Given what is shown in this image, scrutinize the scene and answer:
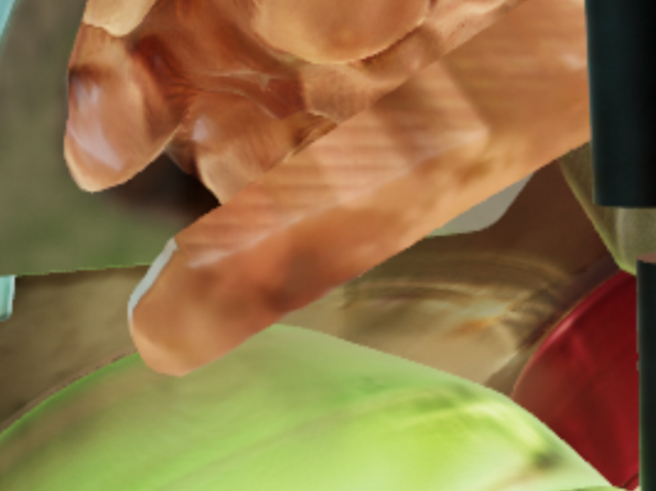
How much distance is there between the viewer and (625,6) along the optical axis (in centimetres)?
11.6

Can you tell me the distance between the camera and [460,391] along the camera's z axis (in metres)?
0.418

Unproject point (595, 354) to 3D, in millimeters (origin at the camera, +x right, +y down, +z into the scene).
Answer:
(128, 52, 572)

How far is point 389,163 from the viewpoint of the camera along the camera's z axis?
203mm

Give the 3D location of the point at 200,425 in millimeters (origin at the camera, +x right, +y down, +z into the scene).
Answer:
(-39, 56, 384)

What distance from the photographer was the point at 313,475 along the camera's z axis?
14.02 inches

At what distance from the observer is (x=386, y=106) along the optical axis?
8.43 inches

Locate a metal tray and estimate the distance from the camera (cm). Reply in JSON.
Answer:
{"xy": [20, 200], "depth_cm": 26.2}

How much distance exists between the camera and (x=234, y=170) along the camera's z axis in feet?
0.979

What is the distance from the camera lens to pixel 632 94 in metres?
0.117

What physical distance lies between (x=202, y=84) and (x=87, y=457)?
163 millimetres

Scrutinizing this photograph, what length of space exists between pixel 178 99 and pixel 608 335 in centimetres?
35.0

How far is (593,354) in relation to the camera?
1.881ft

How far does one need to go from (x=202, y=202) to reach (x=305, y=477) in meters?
0.097

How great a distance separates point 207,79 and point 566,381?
1.173 feet
